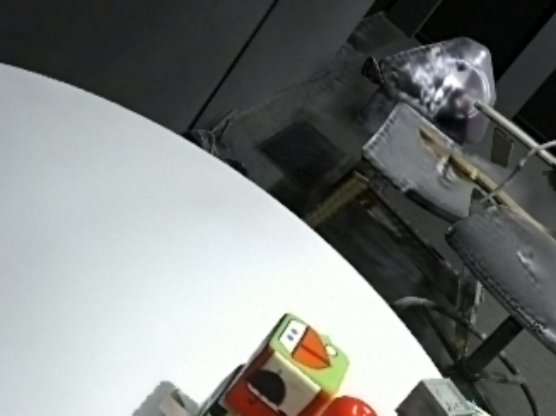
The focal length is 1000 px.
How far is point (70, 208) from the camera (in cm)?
113.2
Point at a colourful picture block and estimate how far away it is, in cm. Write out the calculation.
Position in the image: (266, 382)
Edge pixels: (252, 353), (324, 408)
Span in pixels = √((324 - 252)² + (408 - 353)²) = 91 px
Actual span ≈ 8.2 cm
Distance = focal length × actual span / span in pixels = 1000 × 8.2 / 91 = 90.1 cm
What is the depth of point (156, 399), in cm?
98.4
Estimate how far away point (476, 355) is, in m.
2.50
